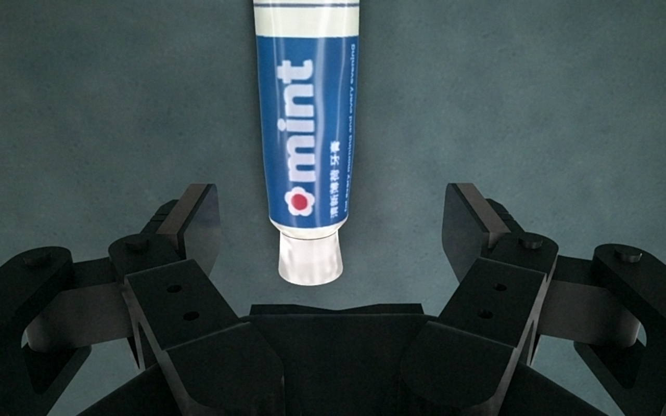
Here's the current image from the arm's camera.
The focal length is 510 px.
| farther target (the point at x=438, y=325, the point at x=477, y=131) | The point at x=477, y=131 |
| distance from camera to the point at x=439, y=65 | 23.7 cm |
| point-to-point distance the point at x=477, y=131–the point at x=375, y=112 | 5.1 cm |
| closest between the point at x=245, y=79 and the point at x=402, y=351 | The point at x=402, y=351 |
| the point at x=375, y=112 distance from lens | 24.5 cm |
| straight-line distance the point at x=439, y=65 to the point at x=402, y=351 | 18.4 cm |
| depth reading for the point at x=93, y=190 | 25.5 cm |
